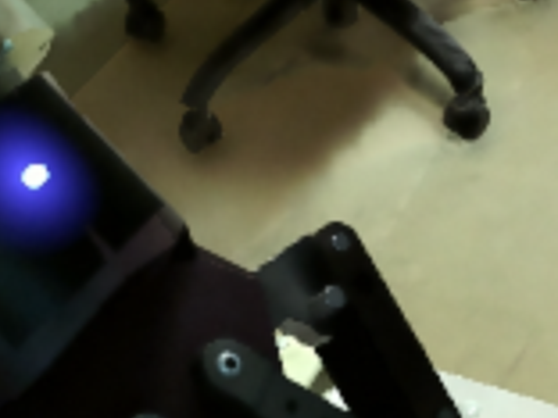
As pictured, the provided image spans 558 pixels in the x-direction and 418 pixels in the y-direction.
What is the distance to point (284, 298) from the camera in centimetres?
34.7

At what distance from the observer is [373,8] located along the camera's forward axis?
83.99 inches

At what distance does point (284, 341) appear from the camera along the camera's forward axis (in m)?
0.64

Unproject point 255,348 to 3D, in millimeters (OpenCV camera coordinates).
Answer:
(-5, 32, 332)

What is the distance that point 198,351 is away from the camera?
31.8 cm

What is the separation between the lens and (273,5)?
215.3 cm

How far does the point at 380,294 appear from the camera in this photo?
35.0cm

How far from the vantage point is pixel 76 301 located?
0.949 feet

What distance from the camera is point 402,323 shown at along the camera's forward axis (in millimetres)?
350

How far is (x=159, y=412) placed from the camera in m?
0.31
